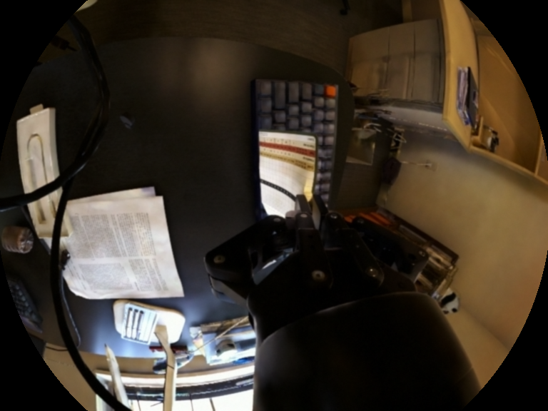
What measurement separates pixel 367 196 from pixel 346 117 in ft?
4.68

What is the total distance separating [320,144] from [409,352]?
27.4cm

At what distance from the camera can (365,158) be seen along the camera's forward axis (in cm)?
101.2

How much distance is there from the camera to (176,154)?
0.24m

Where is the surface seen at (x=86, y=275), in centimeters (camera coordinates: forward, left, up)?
(22.7, 36.7, -13.6)

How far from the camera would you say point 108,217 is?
0.22m

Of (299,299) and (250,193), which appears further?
(250,193)

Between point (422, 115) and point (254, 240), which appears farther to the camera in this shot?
point (422, 115)

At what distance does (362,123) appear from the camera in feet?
3.55

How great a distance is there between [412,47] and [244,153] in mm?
1032

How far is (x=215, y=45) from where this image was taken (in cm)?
19.0

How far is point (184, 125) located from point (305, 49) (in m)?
1.06

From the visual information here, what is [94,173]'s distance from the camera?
0.19 m

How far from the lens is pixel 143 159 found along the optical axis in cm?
21.9

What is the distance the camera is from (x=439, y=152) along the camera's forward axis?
1032 mm

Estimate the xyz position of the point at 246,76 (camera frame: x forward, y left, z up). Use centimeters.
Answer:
(22.8, 3.9, 18.3)

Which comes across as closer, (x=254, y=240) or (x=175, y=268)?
(x=254, y=240)
